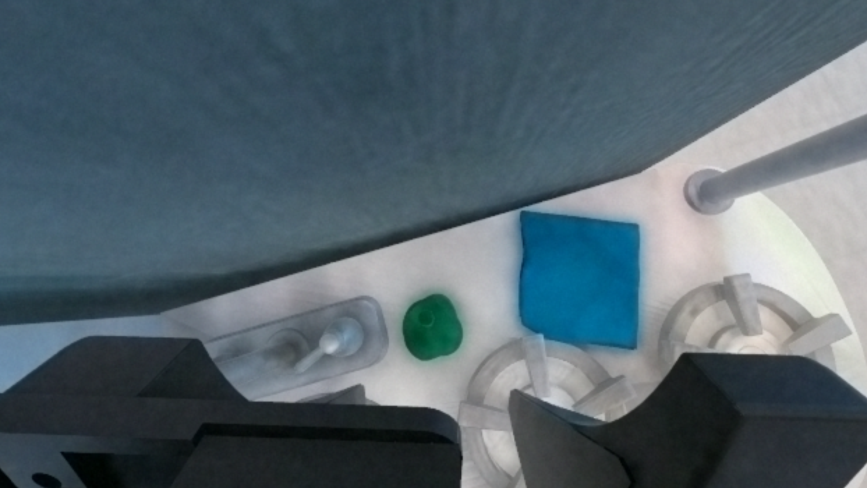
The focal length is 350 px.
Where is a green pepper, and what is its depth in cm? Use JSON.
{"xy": [430, 318], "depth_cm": 26.2}
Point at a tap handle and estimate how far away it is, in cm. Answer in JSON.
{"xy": [339, 345], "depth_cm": 24.2}
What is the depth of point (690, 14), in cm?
10.5
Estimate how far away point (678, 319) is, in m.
0.282
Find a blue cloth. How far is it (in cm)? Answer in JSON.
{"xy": [565, 251], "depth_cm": 29.6}
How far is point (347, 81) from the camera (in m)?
0.097
